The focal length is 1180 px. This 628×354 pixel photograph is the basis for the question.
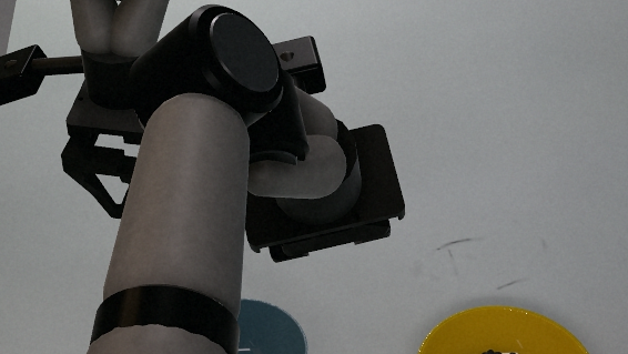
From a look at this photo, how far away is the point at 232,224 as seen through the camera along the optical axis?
1.760 ft

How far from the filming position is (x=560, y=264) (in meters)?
1.141

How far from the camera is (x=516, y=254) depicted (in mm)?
1150

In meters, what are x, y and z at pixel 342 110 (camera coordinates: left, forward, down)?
(-0.031, 1.304, -0.073)

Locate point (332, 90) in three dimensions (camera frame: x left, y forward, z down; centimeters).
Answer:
(-2.1, 132.9, -9.7)

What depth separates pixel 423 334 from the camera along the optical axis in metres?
1.078

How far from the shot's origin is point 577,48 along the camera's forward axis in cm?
138.8

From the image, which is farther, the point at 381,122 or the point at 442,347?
the point at 381,122

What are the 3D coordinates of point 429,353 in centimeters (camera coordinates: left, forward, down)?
(-9.9, 101.4, 15.1)

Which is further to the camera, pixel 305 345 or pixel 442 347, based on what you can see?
pixel 442 347

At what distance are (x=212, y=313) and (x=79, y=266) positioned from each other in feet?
2.173

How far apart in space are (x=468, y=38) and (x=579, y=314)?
0.425 meters

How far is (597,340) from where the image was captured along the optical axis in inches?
42.34

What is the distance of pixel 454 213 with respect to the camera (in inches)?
46.84

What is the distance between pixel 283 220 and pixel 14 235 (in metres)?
0.497

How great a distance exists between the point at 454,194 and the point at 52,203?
0.409m

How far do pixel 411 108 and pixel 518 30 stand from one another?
19.9cm

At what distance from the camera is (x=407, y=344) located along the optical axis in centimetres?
106.9

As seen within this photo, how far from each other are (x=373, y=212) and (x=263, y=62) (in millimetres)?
175

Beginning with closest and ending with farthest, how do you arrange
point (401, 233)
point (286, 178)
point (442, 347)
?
point (286, 178), point (442, 347), point (401, 233)

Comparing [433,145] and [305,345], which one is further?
[433,145]

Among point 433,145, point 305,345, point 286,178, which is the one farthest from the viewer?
point 433,145

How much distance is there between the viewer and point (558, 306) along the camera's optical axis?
3.620ft
